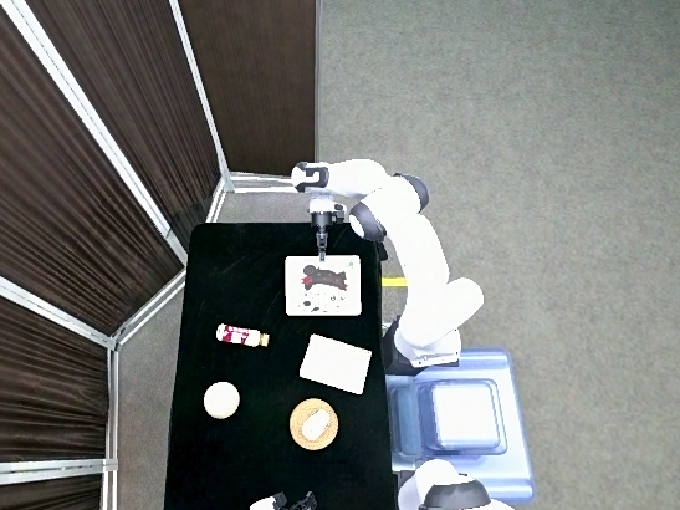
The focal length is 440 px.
Prompt: Do you think the beige notebook at (333,361) or point (303,139) is closer to the camera? Reply in plain English.
Response: It looks like the beige notebook at (333,361) is nearer.

Prompt: The coaster at (295,424) from the beige notebook at (333,361), distance? Reply in plain English.
Response: roughly 0.8 ft

Prompt: What's the depth to the coaster at (295,424)? Reply in plain English.
Response: About 4.6 ft from the camera.

Prompt: What's the distance to point (240,0) from the camera position? Reply in plain English.
Response: Around 5.0 ft.

Prompt: Find the depth of point (129,240). Reply in plain English.
Response: Approximately 5.7 ft.

Prompt: What distance separates point (249,333) from the camera? Reply in plain English.
Response: The camera is 4.8 ft from point (249,333).

